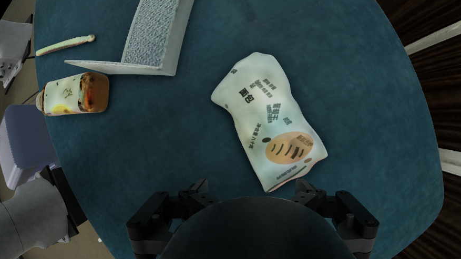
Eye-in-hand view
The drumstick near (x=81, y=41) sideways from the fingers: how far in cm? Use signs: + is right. -31.1
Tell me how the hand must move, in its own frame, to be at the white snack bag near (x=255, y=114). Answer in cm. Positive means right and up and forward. [0.5, 7.3, 5.2]
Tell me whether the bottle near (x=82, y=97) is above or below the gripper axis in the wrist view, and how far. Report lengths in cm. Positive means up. 11.1
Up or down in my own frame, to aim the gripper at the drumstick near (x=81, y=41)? up
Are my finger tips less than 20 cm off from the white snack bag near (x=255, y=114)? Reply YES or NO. YES
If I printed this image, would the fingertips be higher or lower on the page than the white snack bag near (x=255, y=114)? lower
